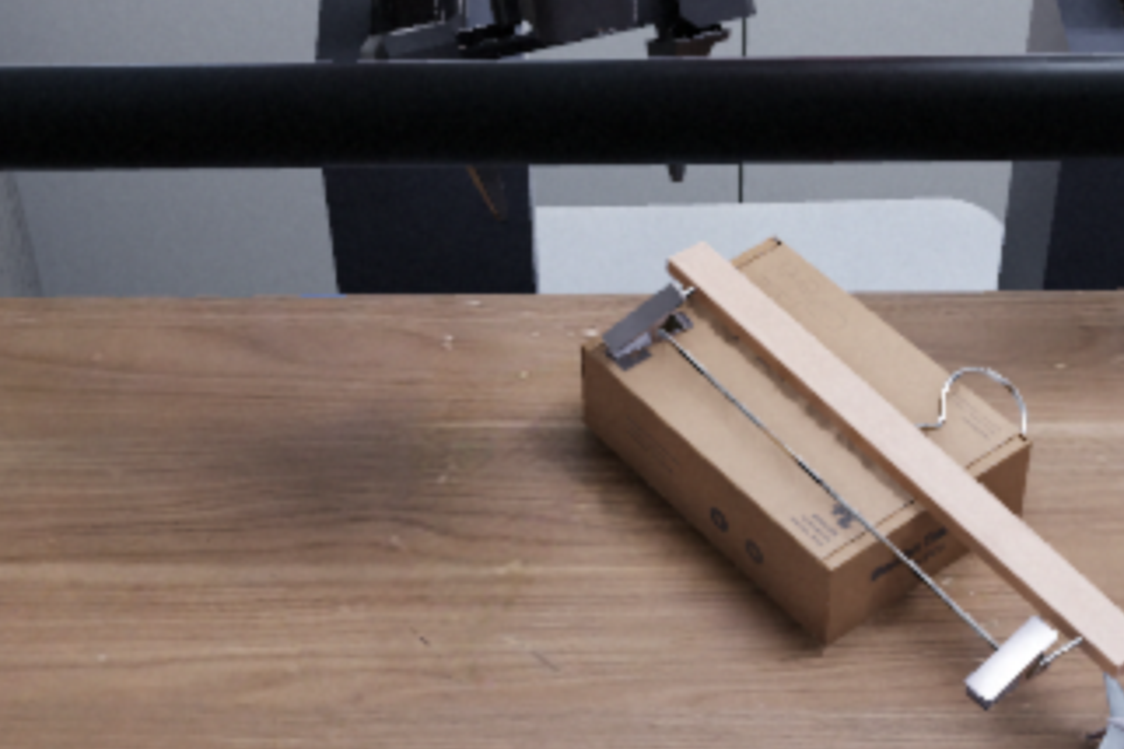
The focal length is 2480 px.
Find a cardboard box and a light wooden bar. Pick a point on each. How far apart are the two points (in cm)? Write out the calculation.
Cardboard box: at (828, 572), depth ≈ 124.8 cm
Light wooden bar: at (772, 330), depth ≈ 134.9 cm
Difference across the image ≈ 12.2 cm
Depth difference = 134.9 - 124.8 = 10.1 cm
Total distance = √(difference across the image² + depth difference²) = √(12.2² + 10.1²) = 15.8 cm
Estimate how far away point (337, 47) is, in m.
1.67
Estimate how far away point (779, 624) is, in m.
1.30
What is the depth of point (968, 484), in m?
1.27
